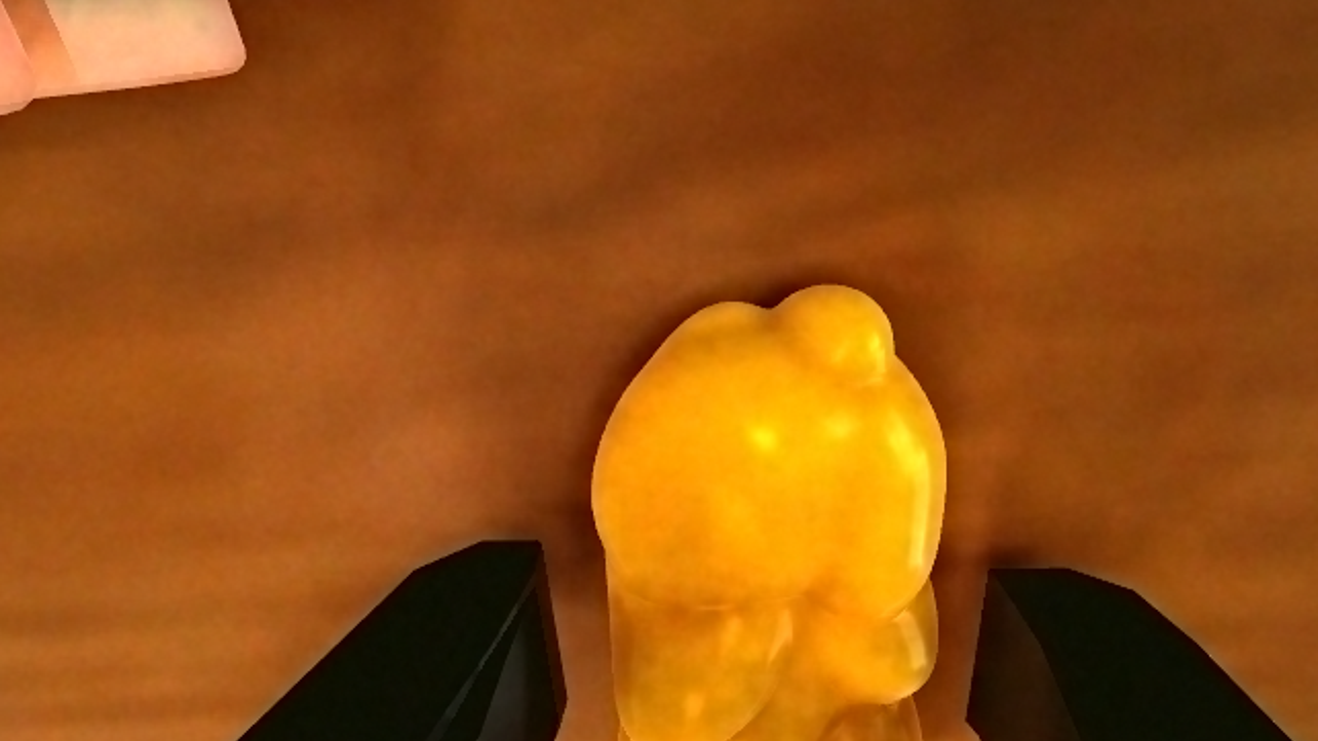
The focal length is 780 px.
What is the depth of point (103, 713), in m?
0.11
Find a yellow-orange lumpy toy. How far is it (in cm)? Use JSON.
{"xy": [727, 440], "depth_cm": 6.4}
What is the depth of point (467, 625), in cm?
7.3
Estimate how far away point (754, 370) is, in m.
0.07
